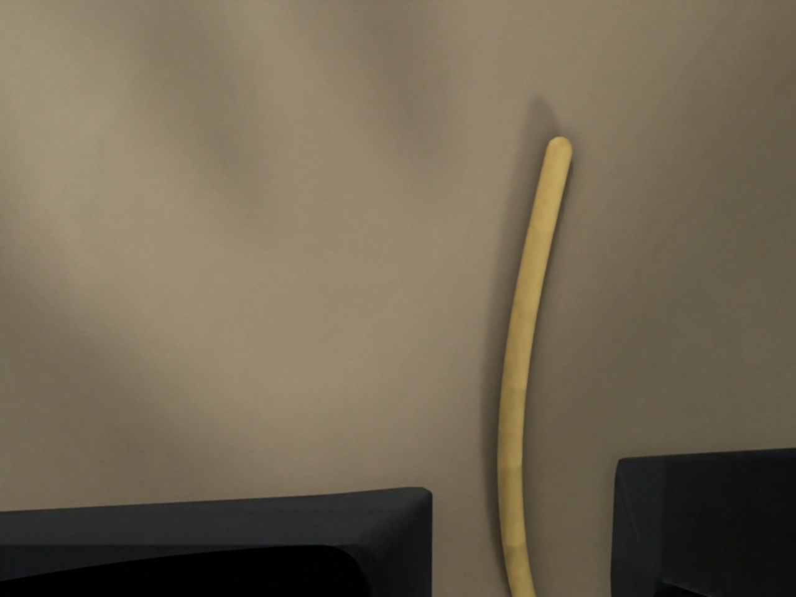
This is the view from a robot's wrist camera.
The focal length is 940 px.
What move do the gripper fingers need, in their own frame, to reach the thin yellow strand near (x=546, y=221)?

Move the gripper 0.2 inches right, 1.2 inches up and 0.7 inches forward.

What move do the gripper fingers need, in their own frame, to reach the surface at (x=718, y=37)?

Move the gripper 0.9 inches right, 1.9 inches up and 0.9 inches forward.

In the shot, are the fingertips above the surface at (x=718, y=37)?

No.

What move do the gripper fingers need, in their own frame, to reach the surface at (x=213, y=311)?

Move the gripper 1.3 inches left, 0.7 inches up and 0.8 inches forward.

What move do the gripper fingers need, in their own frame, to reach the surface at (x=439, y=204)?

Move the gripper 0.3 inches left, 1.2 inches up and 0.8 inches forward.

